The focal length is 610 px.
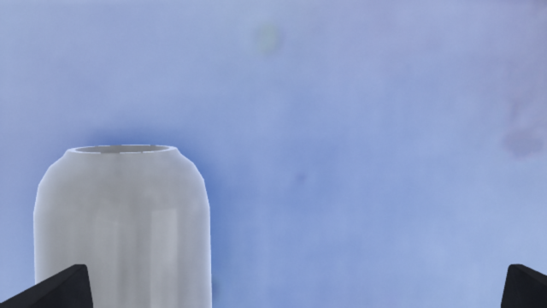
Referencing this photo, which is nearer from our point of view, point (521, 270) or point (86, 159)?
point (521, 270)

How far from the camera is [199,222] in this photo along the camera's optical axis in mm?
210

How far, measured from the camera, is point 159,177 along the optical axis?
0.656 feet

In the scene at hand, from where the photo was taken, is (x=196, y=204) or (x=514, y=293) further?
(x=196, y=204)

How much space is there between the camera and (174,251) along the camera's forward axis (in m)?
0.20

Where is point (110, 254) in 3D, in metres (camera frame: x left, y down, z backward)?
(0.051, 0.031, -0.192)

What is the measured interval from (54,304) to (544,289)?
0.327 feet

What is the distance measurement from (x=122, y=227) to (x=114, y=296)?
22 millimetres

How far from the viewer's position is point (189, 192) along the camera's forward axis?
0.678 ft

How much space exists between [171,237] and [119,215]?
1.9 centimetres

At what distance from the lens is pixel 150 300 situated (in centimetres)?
19.6

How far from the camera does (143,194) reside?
0.20 m

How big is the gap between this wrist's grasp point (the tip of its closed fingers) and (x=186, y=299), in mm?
69

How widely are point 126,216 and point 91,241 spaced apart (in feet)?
0.04

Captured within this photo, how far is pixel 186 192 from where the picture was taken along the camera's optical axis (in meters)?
0.21

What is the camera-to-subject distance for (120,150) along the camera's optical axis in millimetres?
234

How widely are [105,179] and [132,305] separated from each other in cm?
4.1

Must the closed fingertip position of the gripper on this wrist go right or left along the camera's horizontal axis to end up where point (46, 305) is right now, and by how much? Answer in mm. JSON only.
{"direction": "left", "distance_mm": 50}

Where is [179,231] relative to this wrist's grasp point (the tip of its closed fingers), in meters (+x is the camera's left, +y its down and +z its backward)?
(0.036, -0.007, -0.054)

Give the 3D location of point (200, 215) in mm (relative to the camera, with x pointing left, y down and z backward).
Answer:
(25, 21, -211)

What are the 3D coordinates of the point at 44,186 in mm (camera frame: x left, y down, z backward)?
(76, 11, -203)

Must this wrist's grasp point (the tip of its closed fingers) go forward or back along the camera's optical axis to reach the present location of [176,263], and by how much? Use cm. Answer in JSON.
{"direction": "forward", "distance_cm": 5.3}

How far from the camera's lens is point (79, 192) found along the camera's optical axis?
193 mm

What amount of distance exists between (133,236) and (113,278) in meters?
0.01

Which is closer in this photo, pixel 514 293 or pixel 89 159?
pixel 514 293
